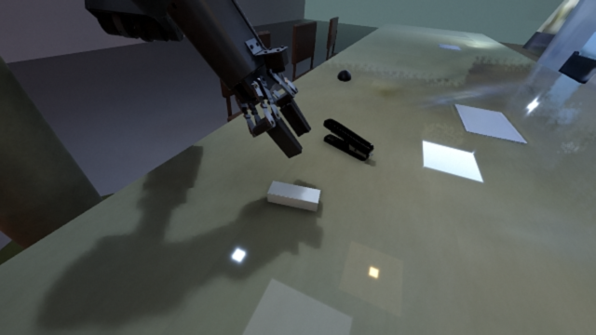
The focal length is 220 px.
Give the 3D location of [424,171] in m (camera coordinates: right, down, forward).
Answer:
(0.255, 0.008, 0.444)

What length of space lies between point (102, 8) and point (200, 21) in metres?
0.339

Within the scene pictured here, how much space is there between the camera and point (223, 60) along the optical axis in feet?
0.780

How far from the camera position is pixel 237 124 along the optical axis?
54.7 cm

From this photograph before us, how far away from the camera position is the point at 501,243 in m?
0.320

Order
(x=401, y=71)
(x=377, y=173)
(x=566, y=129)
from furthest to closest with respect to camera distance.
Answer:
1. (x=401, y=71)
2. (x=566, y=129)
3. (x=377, y=173)

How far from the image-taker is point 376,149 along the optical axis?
498 millimetres

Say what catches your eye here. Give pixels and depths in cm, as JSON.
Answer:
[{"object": "black stapler", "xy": [358, 144], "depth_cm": 44.7}, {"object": "white box", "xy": [311, 199], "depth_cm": 33.4}, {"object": "white paper sheet", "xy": [502, 129], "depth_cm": 61.6}, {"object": "chair", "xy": [299, 41], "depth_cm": 169.6}]

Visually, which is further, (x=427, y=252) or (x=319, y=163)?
(x=319, y=163)

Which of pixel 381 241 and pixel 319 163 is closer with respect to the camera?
pixel 381 241

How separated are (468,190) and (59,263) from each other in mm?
620

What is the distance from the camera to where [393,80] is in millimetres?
932

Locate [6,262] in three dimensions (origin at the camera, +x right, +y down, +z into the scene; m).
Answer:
(-0.337, 0.111, 0.254)

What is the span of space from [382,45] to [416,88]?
98.6cm

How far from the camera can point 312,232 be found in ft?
1.030

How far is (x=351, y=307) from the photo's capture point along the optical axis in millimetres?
241

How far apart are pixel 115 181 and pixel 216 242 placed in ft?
4.997

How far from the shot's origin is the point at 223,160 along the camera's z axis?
1.410ft
